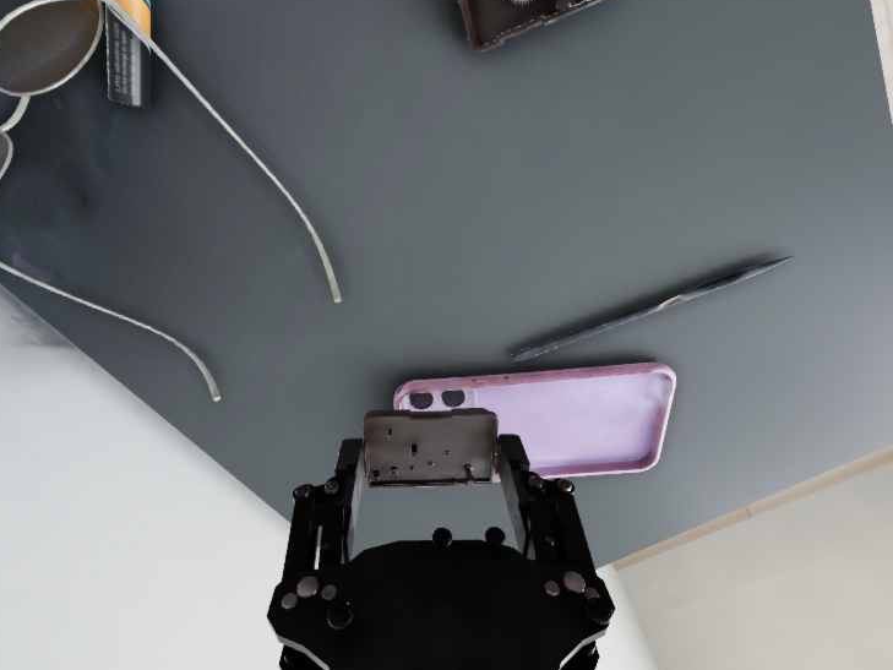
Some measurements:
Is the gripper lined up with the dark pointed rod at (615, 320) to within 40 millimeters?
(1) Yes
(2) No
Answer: 2
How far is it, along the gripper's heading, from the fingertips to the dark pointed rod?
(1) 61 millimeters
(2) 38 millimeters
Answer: 1
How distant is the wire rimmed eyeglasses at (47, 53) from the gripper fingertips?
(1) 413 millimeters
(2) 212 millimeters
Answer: 2
